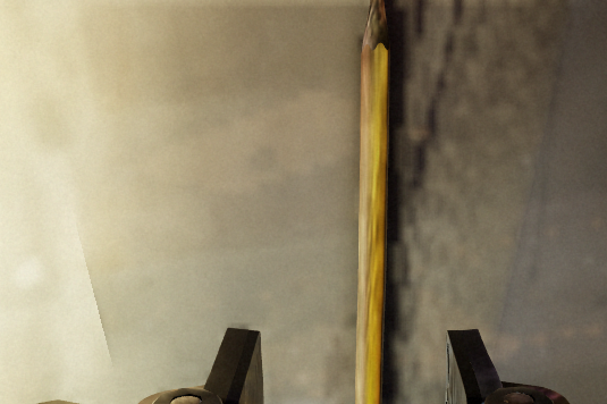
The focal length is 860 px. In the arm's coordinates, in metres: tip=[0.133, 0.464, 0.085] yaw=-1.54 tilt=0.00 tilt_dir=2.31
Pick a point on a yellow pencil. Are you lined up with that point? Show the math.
Yellow pencil: at (367, 274)
Where the gripper would land: (355, 292)
Error right in the image ≈ 0.003 m
Error up in the image ≈ 0.008 m
Image right, in the arm's axes = (cos(yaw), sin(yaw)) = (cos(-1.54), sin(-1.54)) = (0.031, -1.000)
Image up, in the arm's axes = (-sin(yaw), cos(yaw)) = (1.000, 0.031)
Move = error right × image right + error up × image up = 0.003 × (0.031, -1.000) + 0.008 × (1.000, 0.031) = (0.008, -0.003) m
Goal = tip + move = (0.133, 0.464) + (0.008, -0.003) = (0.141, 0.461) m
Length of the move = √(0.008² + (-0.003)²) = 0.009 m
Lined up (within 0.02 m)? 0.009 < 0.02, so yes
